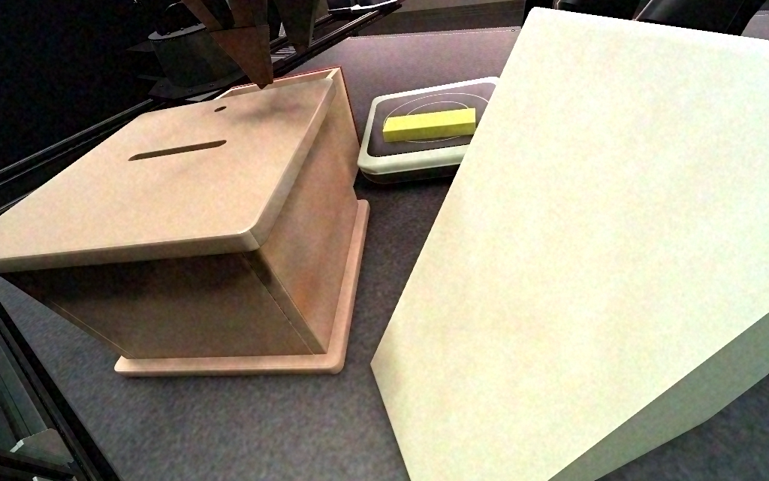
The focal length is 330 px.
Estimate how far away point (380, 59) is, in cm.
60.1
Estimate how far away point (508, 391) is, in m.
0.10
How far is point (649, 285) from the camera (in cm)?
6.7
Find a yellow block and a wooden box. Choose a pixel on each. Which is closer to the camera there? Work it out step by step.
Yellow block: at (463, 119), depth ≈ 27.7 cm
Wooden box: at (207, 234), depth ≈ 11.6 cm
Comparison: 11.6 < 27.7
Closer to the camera: wooden box
